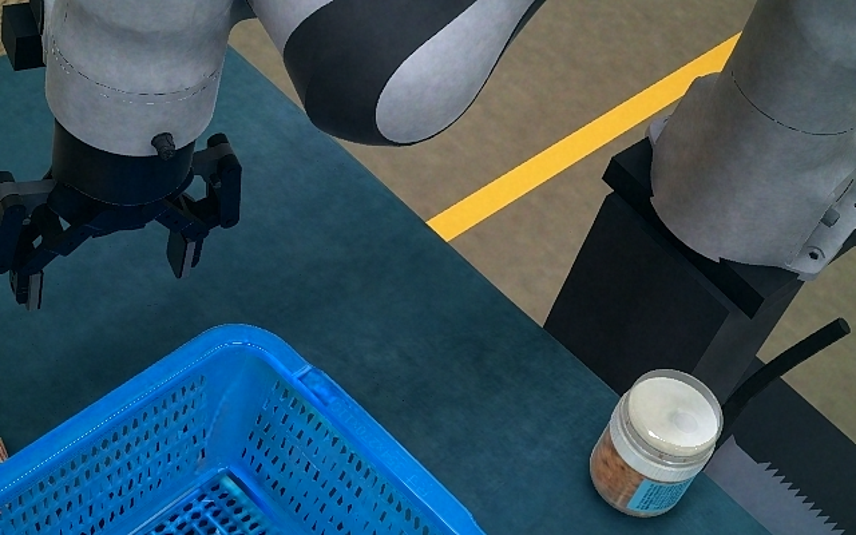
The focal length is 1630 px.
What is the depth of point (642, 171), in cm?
132.3
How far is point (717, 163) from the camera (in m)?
1.246
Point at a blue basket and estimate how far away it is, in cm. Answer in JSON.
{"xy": [246, 379], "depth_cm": 104.1}
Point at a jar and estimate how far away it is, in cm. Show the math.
Pixel: (649, 494)
Endpoints: (592, 452), (674, 504)
Size in the image = √((674 - 592)² + (504 - 452)²) = 97 px
True size ≈ 6.6 cm
Distance = focal length · true size / size in the image = 1630 · 6.6 / 97 = 110.9 cm
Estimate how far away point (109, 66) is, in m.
0.784
